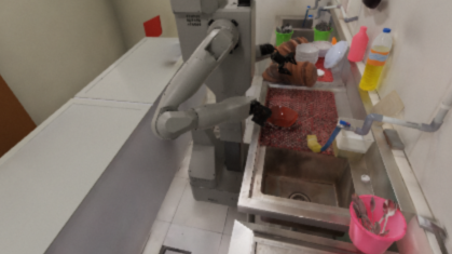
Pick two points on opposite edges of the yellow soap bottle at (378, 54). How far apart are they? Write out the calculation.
True size ≈ 31.4 cm
Edge pixels: (366, 90), (386, 32)
Size in pixels = √((386 − 366)² + (90 − 32)²) = 61 px
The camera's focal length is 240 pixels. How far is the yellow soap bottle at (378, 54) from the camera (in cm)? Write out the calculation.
Distance = focal length × true size / size in pixels = 240 × 31.4 / 61 = 123.5 cm
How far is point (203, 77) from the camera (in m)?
1.008
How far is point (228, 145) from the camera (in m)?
1.732
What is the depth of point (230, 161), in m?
1.835
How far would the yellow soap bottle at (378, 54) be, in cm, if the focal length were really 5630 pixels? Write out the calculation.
Distance = focal length × true size / size in pixels = 5630 × 31.4 / 61 = 2898.1 cm
